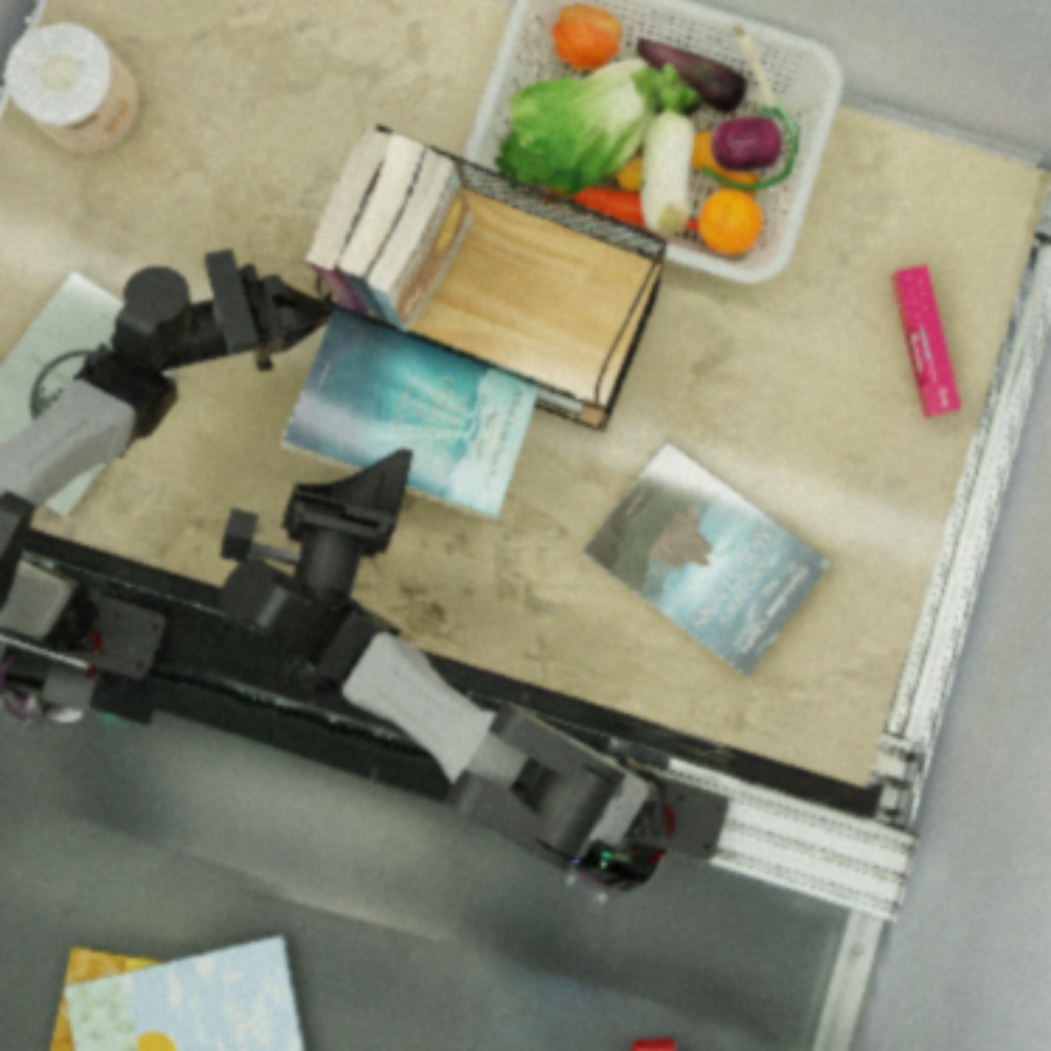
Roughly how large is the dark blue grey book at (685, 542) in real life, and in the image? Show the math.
Actual size ≈ 21.6 cm
Opposite edges: (624, 496), (789, 620)
Apparent size = √((789 - 624)² + (620 - 496)²) = 206 px
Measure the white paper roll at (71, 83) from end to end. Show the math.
Actual size ≈ 14.2 cm
Opposite edges: (19, 39), (127, 131)
Apparent size = √((127 - 19)² + (131 - 39)²) = 142 px
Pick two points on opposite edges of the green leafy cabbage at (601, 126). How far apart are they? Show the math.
Actual size ≈ 17.6 cm
Opposite edges: (500, 152), (662, 112)
Apparent size = √((662 - 500)² + (152 - 112)²) = 167 px
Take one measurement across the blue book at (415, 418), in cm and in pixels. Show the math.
Actual size ≈ 21.5 cm
Opposite edges: (306, 377), (516, 456)
Apparent size = √((516 - 306)² + (456 - 377)²) = 224 px
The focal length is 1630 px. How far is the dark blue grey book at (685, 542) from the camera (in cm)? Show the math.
Depth = focal length · actual size / apparent size = 1630 · 21.6 / 206 = 170.9 cm
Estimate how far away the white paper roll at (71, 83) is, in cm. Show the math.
Depth = focal length · actual size / apparent size = 1630 · 14.2 / 142 = 163.0 cm
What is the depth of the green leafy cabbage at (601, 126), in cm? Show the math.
Depth = focal length · actual size / apparent size = 1630 · 17.6 / 167 = 171.8 cm
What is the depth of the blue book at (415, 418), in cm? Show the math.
Depth = focal length · actual size / apparent size = 1630 · 21.5 / 224 = 156.5 cm
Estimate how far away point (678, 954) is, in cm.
167.2
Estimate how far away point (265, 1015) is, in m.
1.618
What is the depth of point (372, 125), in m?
1.786
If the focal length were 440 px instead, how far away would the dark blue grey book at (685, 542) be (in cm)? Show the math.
Depth = focal length · actual size / apparent size = 440 · 21.6 / 206 = 46.1 cm
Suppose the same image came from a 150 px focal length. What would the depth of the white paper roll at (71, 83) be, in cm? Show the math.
Depth = focal length · actual size / apparent size = 150 · 14.2 / 142 = 15.0 cm
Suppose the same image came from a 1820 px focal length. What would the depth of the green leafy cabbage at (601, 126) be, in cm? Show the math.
Depth = focal length · actual size / apparent size = 1820 · 17.6 / 167 = 191.8 cm
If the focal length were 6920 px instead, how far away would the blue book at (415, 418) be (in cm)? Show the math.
Depth = focal length · actual size / apparent size = 6920 · 21.5 / 224 = 664.2 cm
